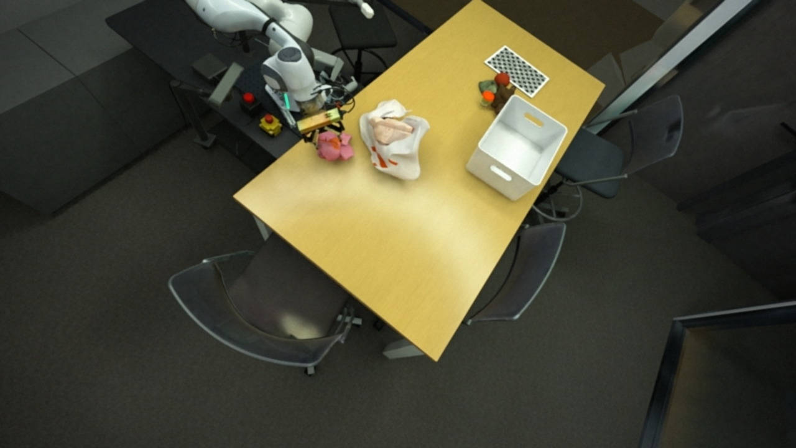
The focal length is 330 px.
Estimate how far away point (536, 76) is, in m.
1.776
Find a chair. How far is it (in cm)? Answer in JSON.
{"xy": [288, 320], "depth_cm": 126.1}
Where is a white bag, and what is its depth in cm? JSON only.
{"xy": [405, 168], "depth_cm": 126.3}
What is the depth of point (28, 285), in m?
1.789
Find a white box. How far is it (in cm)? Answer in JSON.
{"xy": [507, 157], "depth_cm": 150.8}
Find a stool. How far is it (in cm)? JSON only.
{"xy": [373, 32], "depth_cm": 208.5}
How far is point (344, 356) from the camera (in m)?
1.969
